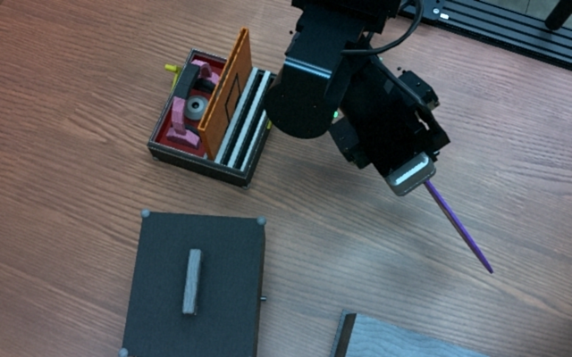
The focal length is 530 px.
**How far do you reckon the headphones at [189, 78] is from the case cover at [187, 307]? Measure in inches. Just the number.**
11.2

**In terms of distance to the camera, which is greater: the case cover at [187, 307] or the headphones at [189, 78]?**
headphones

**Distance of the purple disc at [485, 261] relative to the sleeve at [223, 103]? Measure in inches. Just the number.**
13.7

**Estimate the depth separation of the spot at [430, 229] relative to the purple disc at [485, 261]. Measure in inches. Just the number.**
8.2

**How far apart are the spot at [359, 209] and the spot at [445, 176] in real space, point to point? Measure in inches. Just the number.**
5.2

